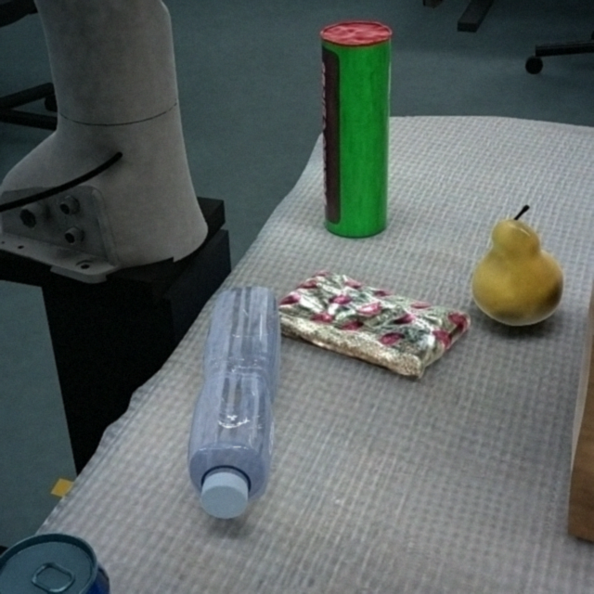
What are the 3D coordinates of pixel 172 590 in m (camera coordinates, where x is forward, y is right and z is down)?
(0.661, -0.080, 0.187)

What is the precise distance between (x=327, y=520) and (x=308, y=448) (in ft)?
0.249

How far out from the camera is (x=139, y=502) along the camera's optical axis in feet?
2.395

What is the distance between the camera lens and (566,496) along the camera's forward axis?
72.9 cm

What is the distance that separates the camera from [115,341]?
101.4 centimetres

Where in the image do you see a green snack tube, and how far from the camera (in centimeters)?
(356, 209), 102.9 centimeters

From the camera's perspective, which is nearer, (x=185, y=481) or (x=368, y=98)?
(x=185, y=481)

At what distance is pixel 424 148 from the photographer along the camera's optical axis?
1.228 metres

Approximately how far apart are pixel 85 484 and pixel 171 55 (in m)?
0.392

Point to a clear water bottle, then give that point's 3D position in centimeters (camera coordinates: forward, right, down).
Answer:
(245, 446), at (69.7, -3.5, 10.1)

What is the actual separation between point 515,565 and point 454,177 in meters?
0.575

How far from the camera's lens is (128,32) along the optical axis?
2.838 feet

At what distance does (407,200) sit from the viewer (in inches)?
43.86

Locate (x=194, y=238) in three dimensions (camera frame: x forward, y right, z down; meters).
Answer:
(0.997, -0.099, -0.056)

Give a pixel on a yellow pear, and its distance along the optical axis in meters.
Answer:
(517, 263), 0.865 meters

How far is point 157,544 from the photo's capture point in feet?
2.282

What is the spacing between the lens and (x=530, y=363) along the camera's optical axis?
861 mm

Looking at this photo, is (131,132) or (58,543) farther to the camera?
(131,132)

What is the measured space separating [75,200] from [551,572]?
52.9 centimetres

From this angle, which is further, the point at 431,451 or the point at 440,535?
the point at 431,451
